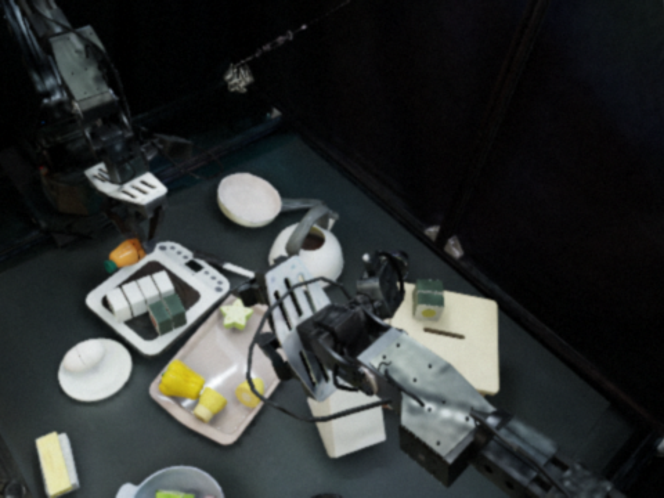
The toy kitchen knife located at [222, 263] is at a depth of 38.7 inches.
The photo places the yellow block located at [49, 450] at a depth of 29.6 inches.
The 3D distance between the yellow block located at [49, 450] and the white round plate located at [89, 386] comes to 4.3 inches.
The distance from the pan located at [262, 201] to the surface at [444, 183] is 13.1 inches.
